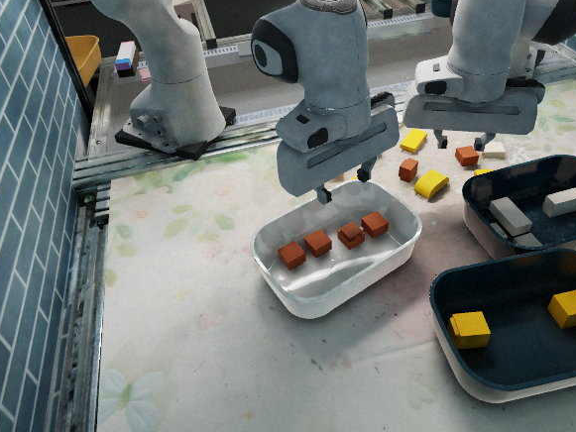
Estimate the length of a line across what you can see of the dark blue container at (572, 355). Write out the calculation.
Physical size ≈ 16.9 cm
Opposite edges: (527, 252), (559, 389)
Size in the image = sqrt((559 - 527)^2 + (389 - 252)^2) = 141 px
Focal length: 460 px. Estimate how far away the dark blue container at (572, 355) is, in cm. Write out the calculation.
Depth = focal length * physical size / size in the image = 460 * 16.9 / 141 = 55.1 cm
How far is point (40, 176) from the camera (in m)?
0.738
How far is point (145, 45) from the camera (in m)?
0.832
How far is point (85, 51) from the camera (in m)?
1.330
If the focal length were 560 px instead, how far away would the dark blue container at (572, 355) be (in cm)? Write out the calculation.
Depth = focal length * physical size / size in the image = 560 * 16.9 / 141 = 67.1 cm
